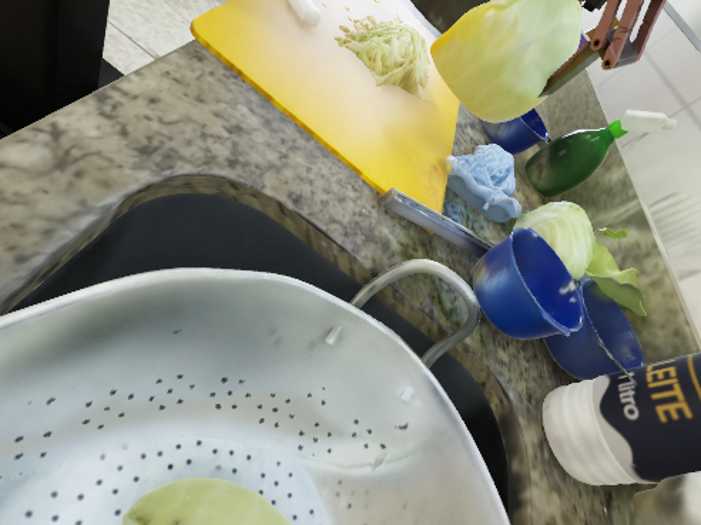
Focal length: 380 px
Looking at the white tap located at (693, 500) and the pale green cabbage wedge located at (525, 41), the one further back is the pale green cabbage wedge.
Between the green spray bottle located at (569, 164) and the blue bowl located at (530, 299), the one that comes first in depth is the blue bowl.
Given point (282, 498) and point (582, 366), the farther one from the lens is point (582, 366).
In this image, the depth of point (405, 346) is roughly 31 cm.
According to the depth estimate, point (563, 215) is 46 cm from the camera.
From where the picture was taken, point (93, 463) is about 24 cm away.
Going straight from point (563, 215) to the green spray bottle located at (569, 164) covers 21 cm.
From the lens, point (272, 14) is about 41 cm away.
